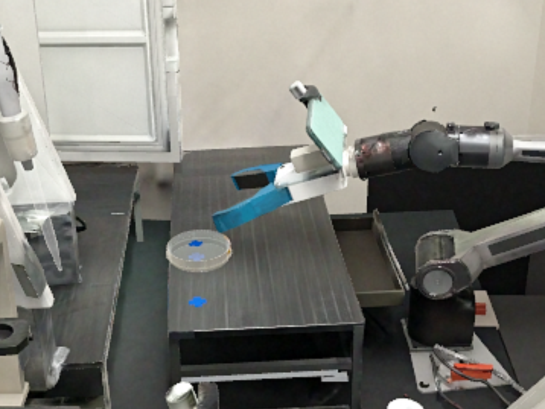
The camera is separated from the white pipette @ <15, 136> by 98.0 cm.
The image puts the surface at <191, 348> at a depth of 131.1 cm.
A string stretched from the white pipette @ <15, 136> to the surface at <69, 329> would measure 26.5 cm.
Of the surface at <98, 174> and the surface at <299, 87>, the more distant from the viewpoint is the surface at <98, 174>.
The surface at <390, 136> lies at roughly 118.4 cm from the camera.
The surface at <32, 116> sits 110.7 cm from the camera.
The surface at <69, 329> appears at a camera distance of 109.0 cm.
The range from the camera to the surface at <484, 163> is 116.5 cm.
